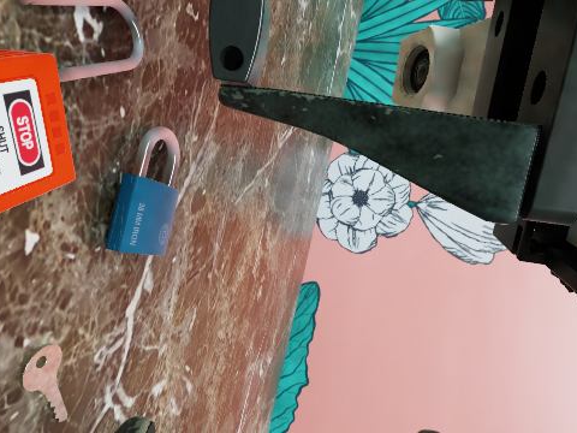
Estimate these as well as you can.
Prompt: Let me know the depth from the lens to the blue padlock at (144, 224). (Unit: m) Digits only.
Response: 0.194

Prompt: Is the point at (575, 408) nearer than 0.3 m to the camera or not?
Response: No.

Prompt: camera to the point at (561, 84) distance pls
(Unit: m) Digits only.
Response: 0.082

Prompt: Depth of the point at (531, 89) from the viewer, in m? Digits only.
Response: 0.097

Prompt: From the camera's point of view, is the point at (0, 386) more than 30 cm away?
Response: No.

